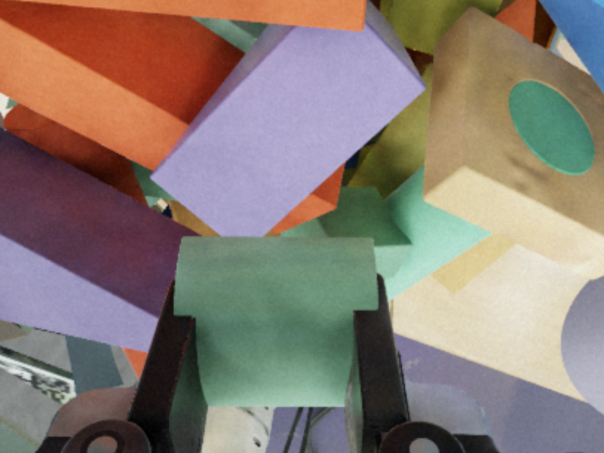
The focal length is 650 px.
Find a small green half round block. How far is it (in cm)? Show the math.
Position in the image: (287, 294)
Edge pixels: (276, 236), (276, 406)
Span in the image = 406 - 236 = 170 px
Physical span ≈ 3.2 cm
Depth = focal length × physical span / span in the image = 650 × 3.2 / 170 = 12.2 cm
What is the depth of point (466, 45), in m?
0.216
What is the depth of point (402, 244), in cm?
25.1
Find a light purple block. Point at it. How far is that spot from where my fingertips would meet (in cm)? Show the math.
Where the fingertips would meet: pixel (281, 310), depth ≈ 13.1 cm
Light purple block: pixel (241, 183), depth ≈ 18.6 cm
Ahead = object depth - fingertip depth = 18.6 - 13.1 = 5.5 cm
Right of the fingertips ≈ -1.4 cm
Down from the fingertips ≈ -3.0 cm
Total distance = √(ahead² + right² + down²) = √(5.5² + (-1.4)² + (-3.0)²) = 6.4 cm
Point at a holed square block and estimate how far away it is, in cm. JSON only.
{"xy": [474, 161], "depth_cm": 19.0}
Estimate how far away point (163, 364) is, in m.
0.103
